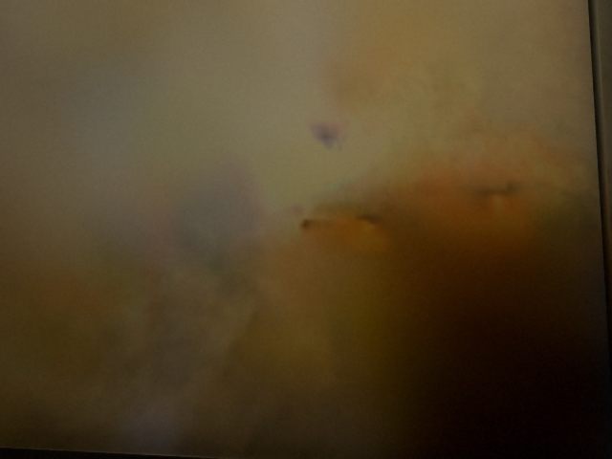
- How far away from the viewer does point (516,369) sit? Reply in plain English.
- About 3.49 m.
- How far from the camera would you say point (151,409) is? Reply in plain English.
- 3.76 m from the camera.
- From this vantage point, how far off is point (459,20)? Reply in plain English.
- Depth: 3.25 m.
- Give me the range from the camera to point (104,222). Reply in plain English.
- Somewhere near 3.62 m.
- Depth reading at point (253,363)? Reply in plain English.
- It's about 3.65 m away.
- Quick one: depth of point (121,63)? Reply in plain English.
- It's about 3.47 m away.
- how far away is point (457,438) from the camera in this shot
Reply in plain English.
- I'd say 3.59 m.
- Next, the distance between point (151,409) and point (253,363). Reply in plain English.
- Best guess: 0.26 m.
